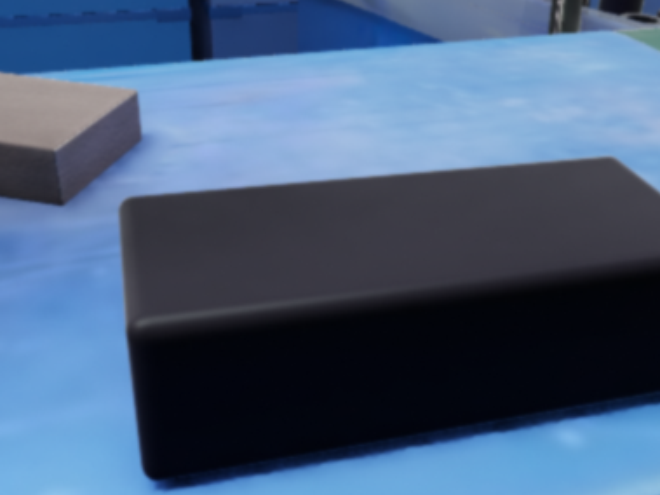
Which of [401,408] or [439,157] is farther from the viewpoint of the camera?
[439,157]

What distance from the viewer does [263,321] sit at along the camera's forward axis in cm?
18.4

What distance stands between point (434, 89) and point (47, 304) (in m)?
0.255

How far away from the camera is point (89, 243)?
0.299 meters

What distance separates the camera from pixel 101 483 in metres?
0.203

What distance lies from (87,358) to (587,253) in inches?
5.62

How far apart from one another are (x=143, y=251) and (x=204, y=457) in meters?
0.051

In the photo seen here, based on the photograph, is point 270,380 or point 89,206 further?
point 89,206

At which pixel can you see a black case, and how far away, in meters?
[599,250], 0.208 meters

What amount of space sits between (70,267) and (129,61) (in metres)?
1.741

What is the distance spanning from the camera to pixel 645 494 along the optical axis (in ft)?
0.661

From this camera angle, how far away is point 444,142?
386 millimetres

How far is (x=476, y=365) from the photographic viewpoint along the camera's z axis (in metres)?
0.206

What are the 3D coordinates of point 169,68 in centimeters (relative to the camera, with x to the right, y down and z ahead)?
(-8.9, -10.0, 46.5)

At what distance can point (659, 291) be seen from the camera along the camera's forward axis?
0.686 ft

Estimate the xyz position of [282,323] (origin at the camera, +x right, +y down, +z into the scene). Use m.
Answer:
(-0.010, 0.017, 0.185)

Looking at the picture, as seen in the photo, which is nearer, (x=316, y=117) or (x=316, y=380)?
(x=316, y=380)

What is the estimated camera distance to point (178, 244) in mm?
206
